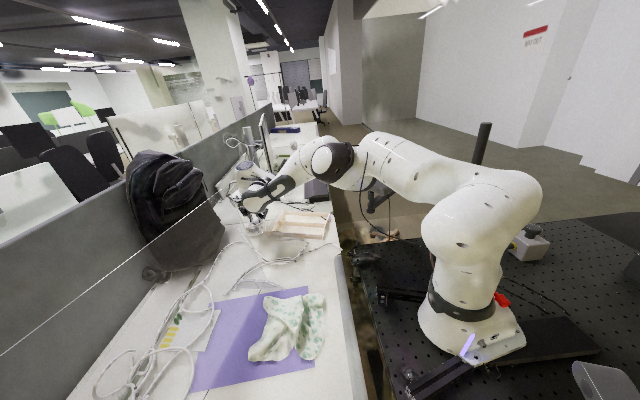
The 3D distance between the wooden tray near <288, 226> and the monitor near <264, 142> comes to 56.4 cm.
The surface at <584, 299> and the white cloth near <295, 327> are 78.7 cm apart.
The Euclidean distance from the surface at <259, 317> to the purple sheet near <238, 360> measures 12.3 cm.
